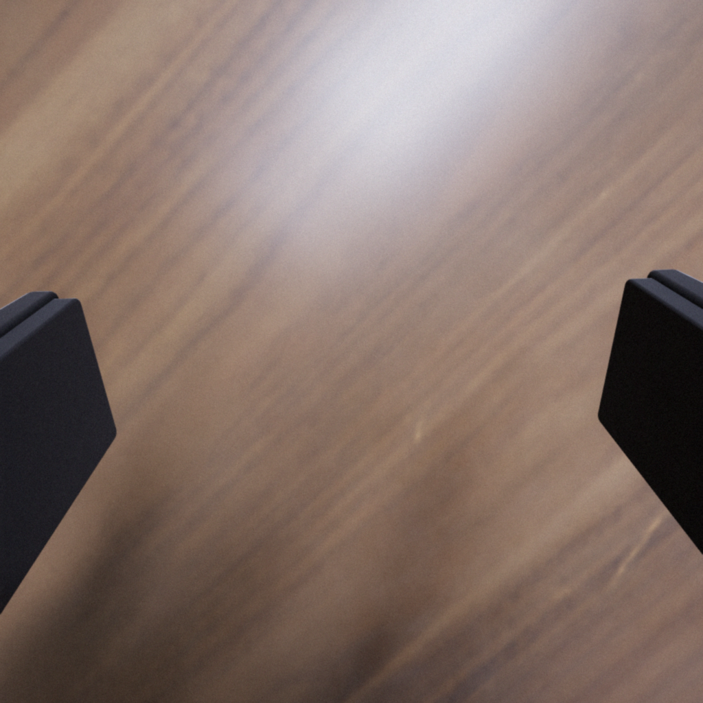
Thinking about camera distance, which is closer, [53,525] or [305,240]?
[53,525]

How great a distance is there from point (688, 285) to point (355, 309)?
0.087 meters

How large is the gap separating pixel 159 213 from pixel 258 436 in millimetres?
64

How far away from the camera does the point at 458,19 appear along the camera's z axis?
0.133 m

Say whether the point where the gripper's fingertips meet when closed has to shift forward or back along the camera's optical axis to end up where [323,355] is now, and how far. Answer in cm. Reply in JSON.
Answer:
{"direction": "forward", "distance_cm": 6.7}

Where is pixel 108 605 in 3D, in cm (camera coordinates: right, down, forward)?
(-6.9, 7.2, 14.9)

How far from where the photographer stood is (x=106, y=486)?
14.5 cm

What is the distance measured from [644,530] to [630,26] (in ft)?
0.443

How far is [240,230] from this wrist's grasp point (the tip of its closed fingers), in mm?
77

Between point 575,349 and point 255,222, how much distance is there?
0.093 meters

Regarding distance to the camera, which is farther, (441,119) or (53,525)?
(441,119)

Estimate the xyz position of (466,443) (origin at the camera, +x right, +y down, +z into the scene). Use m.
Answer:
(0.032, 0.026, 0.146)

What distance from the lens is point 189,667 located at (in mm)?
152

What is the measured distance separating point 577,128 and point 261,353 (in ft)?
0.333

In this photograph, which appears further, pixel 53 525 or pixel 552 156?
pixel 552 156

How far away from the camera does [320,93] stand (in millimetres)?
134

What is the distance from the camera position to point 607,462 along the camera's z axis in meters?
0.147

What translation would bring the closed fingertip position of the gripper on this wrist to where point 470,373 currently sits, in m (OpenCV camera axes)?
(0.032, 0.005, 0.069)

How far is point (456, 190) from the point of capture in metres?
0.138

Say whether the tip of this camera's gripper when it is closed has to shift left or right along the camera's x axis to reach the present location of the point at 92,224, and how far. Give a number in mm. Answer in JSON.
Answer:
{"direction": "left", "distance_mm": 68}

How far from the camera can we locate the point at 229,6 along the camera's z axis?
0.132 meters

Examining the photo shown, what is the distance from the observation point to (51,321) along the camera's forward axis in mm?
63

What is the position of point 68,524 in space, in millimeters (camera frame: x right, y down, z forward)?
(-78, 48, 146)

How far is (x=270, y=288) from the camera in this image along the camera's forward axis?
0.140 metres

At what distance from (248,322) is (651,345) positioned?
3.94 inches
